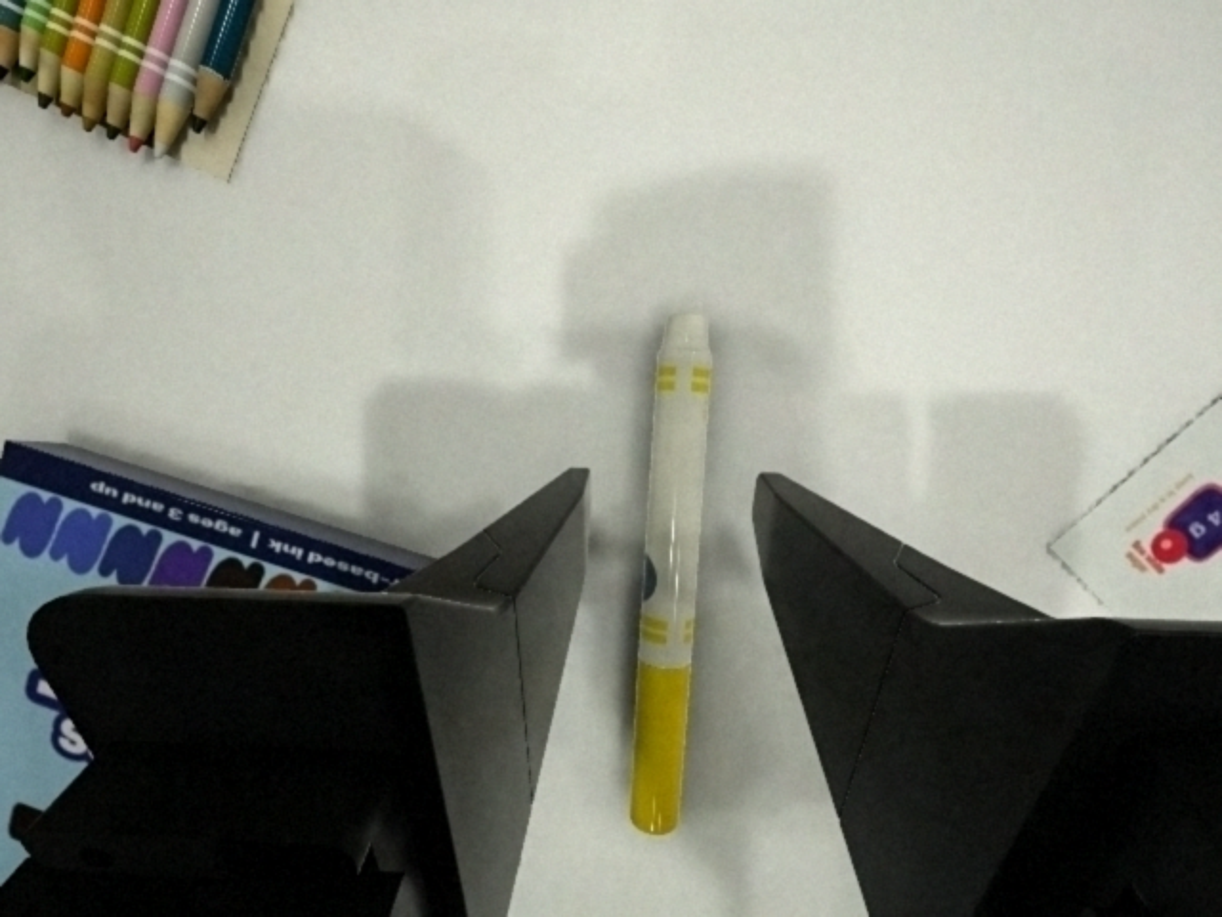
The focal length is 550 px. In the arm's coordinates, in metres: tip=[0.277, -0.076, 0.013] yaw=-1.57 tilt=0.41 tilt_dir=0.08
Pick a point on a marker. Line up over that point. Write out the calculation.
Marker: at (686, 375)
Going straight down, the gripper lands at: (666, 481)
Offset right in the picture ~ 0.004 m
Offset up in the picture ~ 0.027 m
Picture right, in the arm's axes = (cos(yaw), sin(yaw)) = (cos(-1.57), sin(-1.57)) = (0.001, -1.000)
Picture up, in the arm's axes = (-sin(yaw), cos(yaw)) = (1.000, 0.001)
Move = offset right * picture right + offset up * picture up = 0.004 * (0.001, -1.000) + 0.027 * (1.000, 0.001) = (0.027, -0.004) m
Target = tip + move = (0.277, -0.076) + (0.027, -0.004) = (0.304, -0.080) m
Distance to move = sqrt(0.027**2 + (-0.004)**2) = 0.027 m
Lined up before moving (within 0.02 m)? 0.027 >= 0.02, so no
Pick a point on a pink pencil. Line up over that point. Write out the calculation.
Pink pencil: at (159, 62)
Going straight down, the gripper lands at: (666, 481)
Offset right in the picture ~ -0.142 m
Offset up in the picture ~ 0.111 m
Picture right, in the arm's axes = (cos(yaw), sin(yaw)) = (cos(-1.57), sin(-1.57)) = (0.001, -1.000)
Picture up, in the arm's axes = (-sin(yaw), cos(yaw)) = (1.000, 0.001)
Move = offset right * picture right + offset up * picture up = -0.142 * (0.001, -1.000) + 0.111 * (1.000, 0.001) = (0.111, 0.142) m
Target = tip + move = (0.277, -0.076) + (0.111, 0.142) = (0.388, 0.066) m
Distance to move = sqrt(0.111**2 + 0.142**2) = 0.180 m
Lined up before moving (within 0.02 m)? 0.180 >= 0.02, so no
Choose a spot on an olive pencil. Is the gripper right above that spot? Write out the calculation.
Olive pencil: at (128, 56)
Going straight down, the gripper lands at: (666, 481)
Offset right in the picture ~ -0.150 m
Offset up in the picture ~ 0.113 m
Picture right, in the arm's axes = (cos(yaw), sin(yaw)) = (cos(-1.57), sin(-1.57)) = (0.001, -1.000)
Picture up, in the arm's axes = (-sin(yaw), cos(yaw)) = (1.000, 0.001)
Move = offset right * picture right + offset up * picture up = -0.150 * (0.001, -1.000) + 0.113 * (1.000, 0.001) = (0.113, 0.150) m
Target = tip + move = (0.277, -0.076) + (0.113, 0.150) = (0.390, 0.074) m
Distance to move = sqrt(0.113**2 + 0.150**2) = 0.188 m
Lined up (within 0.02 m)? 0.188 >= 0.02, so no
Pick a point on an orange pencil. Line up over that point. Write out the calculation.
Orange pencil: at (75, 71)
Going straight down, the gripper lands at: (666, 481)
Offset right in the picture ~ -0.167 m
Offset up in the picture ~ 0.109 m
Picture right, in the arm's axes = (cos(yaw), sin(yaw)) = (cos(-1.57), sin(-1.57)) = (0.001, -1.000)
Picture up, in the arm's axes = (-sin(yaw), cos(yaw)) = (1.000, 0.001)
Move = offset right * picture right + offset up * picture up = -0.167 * (0.001, -1.000) + 0.109 * (1.000, 0.001) = (0.109, 0.167) m
Target = tip + move = (0.277, -0.076) + (0.109, 0.167) = (0.386, 0.091) m
Distance to move = sqrt(0.109**2 + 0.167**2) = 0.199 m
Lined up before moving (within 0.02 m)? 0.199 >= 0.02, so no
